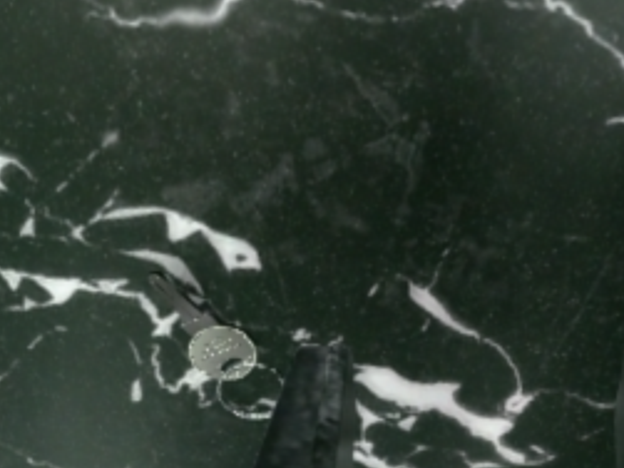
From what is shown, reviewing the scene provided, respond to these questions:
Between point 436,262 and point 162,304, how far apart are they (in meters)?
0.061

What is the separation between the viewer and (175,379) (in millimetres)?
262

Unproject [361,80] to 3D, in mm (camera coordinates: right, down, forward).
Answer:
(10, -30, 220)

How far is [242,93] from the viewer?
8.83 inches

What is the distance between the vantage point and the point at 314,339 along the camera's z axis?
253mm

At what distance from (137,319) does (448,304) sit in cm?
6.8

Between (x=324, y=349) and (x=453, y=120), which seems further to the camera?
(x=453, y=120)

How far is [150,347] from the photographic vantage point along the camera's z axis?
0.258 meters

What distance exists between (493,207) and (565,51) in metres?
0.037

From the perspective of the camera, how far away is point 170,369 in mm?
261

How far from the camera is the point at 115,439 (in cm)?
27.2

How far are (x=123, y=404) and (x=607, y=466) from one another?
114 millimetres

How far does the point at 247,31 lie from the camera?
21.8 cm

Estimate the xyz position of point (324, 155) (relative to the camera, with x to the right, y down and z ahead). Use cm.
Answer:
(0.3, -1.6, 23.0)

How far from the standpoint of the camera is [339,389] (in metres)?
0.122
